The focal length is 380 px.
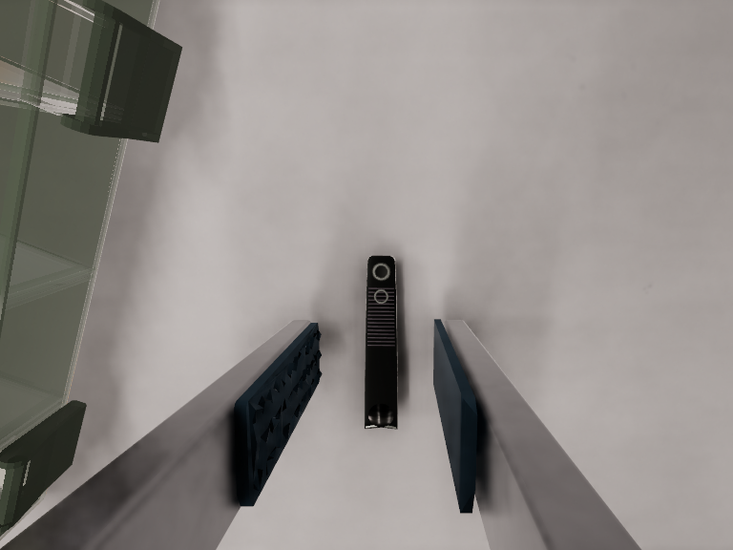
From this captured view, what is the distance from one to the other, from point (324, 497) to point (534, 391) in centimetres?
8.8

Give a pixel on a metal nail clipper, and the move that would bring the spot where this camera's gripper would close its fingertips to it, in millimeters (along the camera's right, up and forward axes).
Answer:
(387, 348), offset (3, 1, 2)

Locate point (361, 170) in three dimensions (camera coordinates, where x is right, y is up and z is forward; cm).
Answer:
(-0.1, 3.1, 11.2)

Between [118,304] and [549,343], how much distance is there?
5.57 inches

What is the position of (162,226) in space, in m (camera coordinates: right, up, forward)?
(-0.061, 0.015, 0.122)

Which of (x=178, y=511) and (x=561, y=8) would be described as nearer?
(x=178, y=511)

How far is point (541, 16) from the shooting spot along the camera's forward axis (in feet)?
0.32

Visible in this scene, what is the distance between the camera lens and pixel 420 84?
0.342 ft

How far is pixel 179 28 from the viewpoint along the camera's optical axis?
0.11 meters

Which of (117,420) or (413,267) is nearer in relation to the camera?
(413,267)

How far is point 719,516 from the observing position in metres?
0.13

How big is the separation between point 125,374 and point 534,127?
0.15 m

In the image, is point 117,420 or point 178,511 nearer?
point 178,511

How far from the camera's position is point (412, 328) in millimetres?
123

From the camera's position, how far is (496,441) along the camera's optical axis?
0.05 metres

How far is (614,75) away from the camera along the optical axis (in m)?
0.10

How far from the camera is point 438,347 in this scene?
0.10 m
